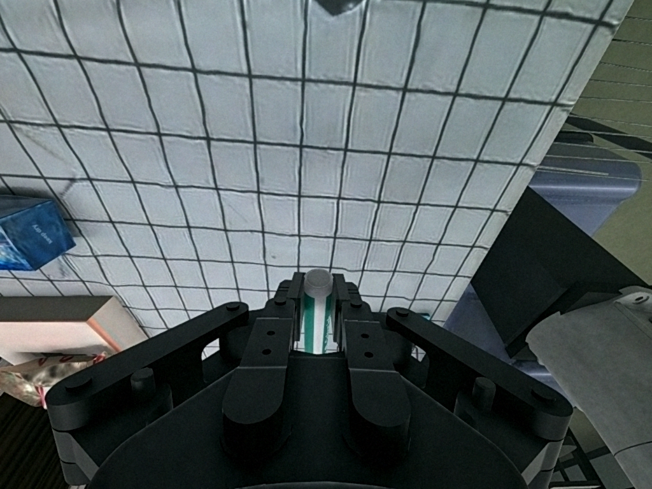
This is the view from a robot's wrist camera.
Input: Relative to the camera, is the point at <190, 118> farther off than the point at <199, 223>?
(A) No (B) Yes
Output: A
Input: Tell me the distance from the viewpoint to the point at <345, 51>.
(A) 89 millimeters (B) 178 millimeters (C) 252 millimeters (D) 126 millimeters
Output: B
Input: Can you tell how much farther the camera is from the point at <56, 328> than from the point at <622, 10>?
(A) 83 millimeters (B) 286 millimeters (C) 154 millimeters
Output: C
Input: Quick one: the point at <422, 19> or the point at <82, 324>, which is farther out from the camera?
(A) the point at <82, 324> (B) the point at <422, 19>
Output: A
